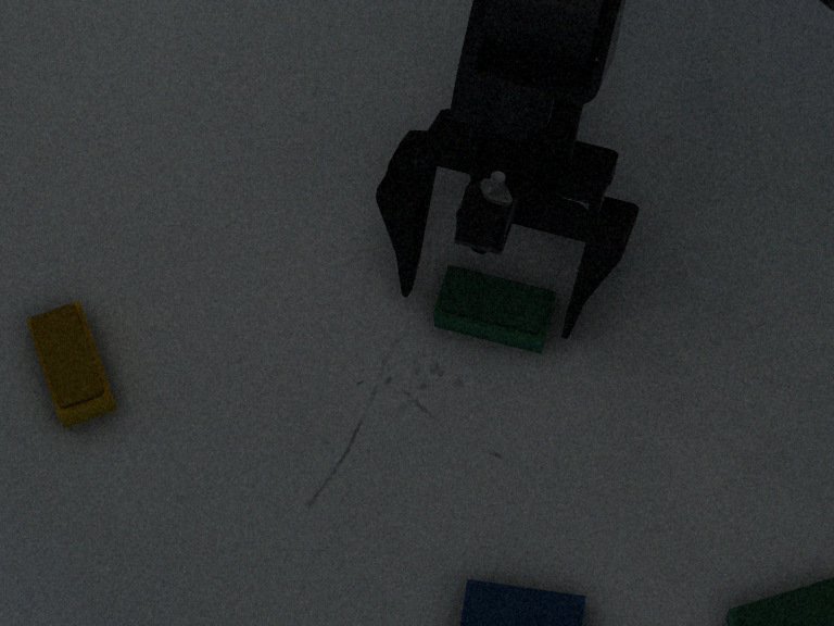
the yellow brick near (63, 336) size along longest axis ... 0.2ft
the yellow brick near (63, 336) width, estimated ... 0.1ft
